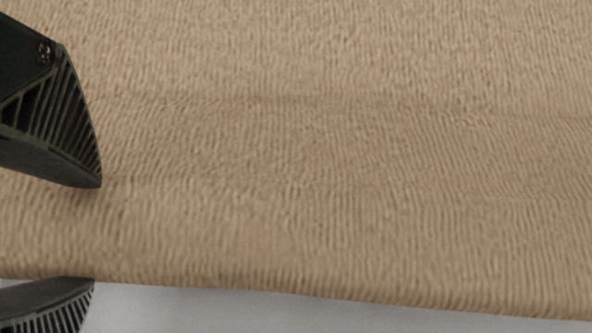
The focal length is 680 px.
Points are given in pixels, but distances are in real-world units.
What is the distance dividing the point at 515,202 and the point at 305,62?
93 millimetres

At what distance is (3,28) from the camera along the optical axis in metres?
0.138

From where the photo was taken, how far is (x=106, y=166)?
211mm

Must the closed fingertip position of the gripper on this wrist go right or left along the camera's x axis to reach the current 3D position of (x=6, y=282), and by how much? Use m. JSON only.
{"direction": "left", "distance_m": 0.032}

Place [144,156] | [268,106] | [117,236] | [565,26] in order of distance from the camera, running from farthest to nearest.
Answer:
[565,26] → [268,106] → [144,156] → [117,236]

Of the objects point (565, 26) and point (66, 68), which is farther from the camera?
point (565, 26)

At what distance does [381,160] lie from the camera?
0.225 m

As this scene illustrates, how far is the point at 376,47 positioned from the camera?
0.861 feet

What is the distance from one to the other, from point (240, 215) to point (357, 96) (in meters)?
0.075

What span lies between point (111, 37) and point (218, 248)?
10.4 cm

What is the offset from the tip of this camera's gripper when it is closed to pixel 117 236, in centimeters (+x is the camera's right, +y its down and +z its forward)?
(1.4, 0.1, -0.7)

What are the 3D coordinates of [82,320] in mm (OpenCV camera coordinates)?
(-58, 42, 183)

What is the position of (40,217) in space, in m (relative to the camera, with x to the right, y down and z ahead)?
(-0.074, 0.015, 0.196)

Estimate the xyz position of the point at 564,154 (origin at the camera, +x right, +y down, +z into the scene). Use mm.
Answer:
(93, -4, 236)

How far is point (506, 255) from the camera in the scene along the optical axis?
203 mm

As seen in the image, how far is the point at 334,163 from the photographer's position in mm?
221

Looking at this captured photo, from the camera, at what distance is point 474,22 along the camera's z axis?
0.271 meters

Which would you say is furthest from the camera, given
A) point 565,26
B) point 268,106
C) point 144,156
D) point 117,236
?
point 565,26

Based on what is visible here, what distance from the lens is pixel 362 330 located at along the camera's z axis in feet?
0.747

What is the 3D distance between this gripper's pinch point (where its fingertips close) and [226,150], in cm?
5.2

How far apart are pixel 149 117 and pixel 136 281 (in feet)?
0.200

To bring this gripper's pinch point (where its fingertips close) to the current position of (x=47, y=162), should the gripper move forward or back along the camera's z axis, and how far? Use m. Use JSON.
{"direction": "back", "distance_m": 0.032}

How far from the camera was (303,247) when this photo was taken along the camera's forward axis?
0.653 ft

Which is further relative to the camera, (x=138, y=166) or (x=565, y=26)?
(x=565, y=26)

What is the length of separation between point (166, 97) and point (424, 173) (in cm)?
9.5

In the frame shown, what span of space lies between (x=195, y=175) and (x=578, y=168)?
0.128 metres

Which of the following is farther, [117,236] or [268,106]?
[268,106]
